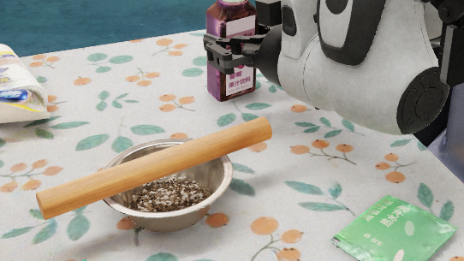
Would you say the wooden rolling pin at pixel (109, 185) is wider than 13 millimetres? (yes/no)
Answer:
Yes
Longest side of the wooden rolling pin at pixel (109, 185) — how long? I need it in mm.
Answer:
A ruler laid along the wooden rolling pin at pixel (109, 185) would read about 241 millimetres.
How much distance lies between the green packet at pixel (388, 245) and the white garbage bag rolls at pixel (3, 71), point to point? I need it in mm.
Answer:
The straight-line distance between the green packet at pixel (388, 245) and the white garbage bag rolls at pixel (3, 71) is 555 millimetres.
